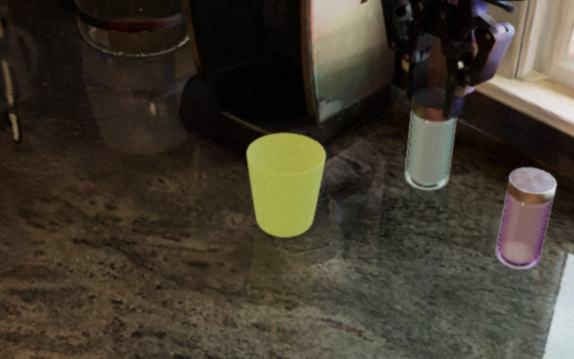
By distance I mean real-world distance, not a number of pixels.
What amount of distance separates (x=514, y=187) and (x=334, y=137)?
11.33 inches

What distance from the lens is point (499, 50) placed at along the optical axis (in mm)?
787

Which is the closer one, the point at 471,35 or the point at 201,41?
the point at 471,35

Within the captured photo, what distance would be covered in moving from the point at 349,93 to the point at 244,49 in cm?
18.0

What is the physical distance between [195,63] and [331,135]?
0.638 ft

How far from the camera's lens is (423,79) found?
87.5 cm

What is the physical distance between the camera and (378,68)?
1097mm

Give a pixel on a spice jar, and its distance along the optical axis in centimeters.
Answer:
(528, 221), 85.3 centimeters

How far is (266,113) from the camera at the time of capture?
1.067 metres

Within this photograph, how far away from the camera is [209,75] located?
1.148 metres

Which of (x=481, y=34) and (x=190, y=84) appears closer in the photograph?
(x=481, y=34)

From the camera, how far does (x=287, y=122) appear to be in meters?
1.058

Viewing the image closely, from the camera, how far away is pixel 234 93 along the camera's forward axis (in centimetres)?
110.3

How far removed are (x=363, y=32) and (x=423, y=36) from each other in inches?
8.13

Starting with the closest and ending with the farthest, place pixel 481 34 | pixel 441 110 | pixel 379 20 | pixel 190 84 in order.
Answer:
1. pixel 481 34
2. pixel 441 110
3. pixel 379 20
4. pixel 190 84

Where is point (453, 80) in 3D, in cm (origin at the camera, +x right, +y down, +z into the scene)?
(14.9, -8.8, 82.0)

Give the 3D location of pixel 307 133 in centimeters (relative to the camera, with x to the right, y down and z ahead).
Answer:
(2.3, -5.2, 103.9)

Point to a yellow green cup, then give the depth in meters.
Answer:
(279, 208), 0.891 meters

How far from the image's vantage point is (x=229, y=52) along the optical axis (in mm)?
1159
